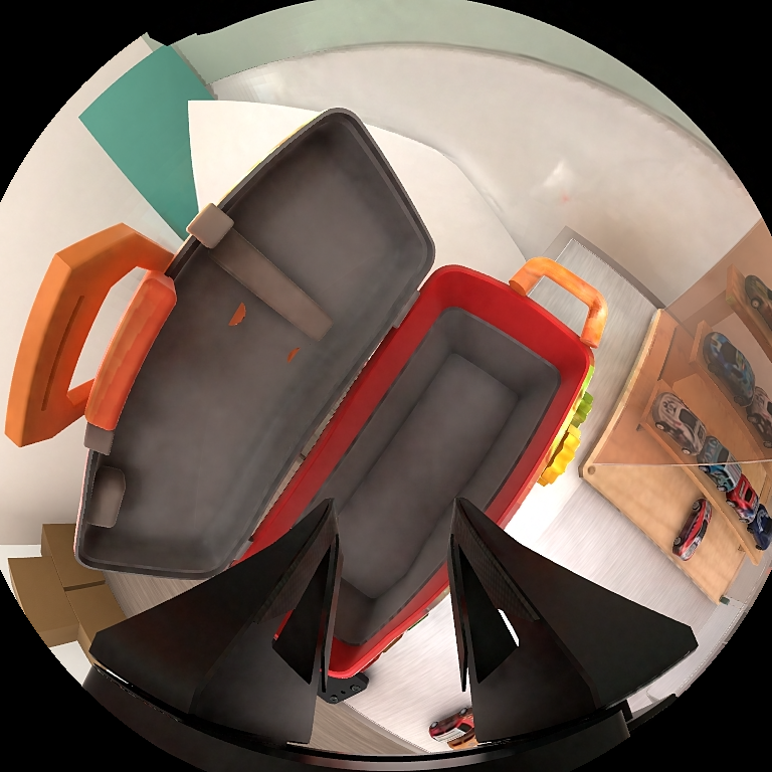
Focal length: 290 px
Q: Which horizontal and vertical shift centers the end effector on the spot at (312,365) (inches)? Leave out the unit. Count right and down as positive.
A: [-1.8, -1.0]
Q: how far till the fingertips are even with the spot at (312,365)
Answer in inches. Leave out the unit.
A: 3.4
Q: Should the end effector go left or right so it's aligned with the spot at (362,264)?
A: left
Q: Which way should I jog the tool to line it up with the spot at (618,505), left or right?
A: right
